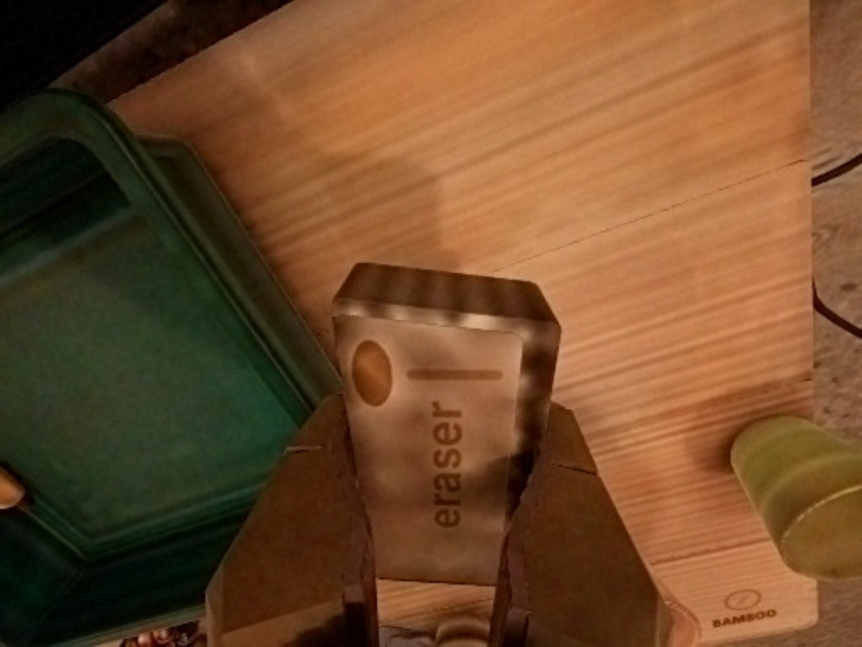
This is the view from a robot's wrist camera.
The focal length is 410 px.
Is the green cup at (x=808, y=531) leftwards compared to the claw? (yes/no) No
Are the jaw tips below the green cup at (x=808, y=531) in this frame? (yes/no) No
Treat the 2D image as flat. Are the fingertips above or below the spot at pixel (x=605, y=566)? Above
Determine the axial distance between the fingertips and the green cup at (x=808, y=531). ~4.3 cm
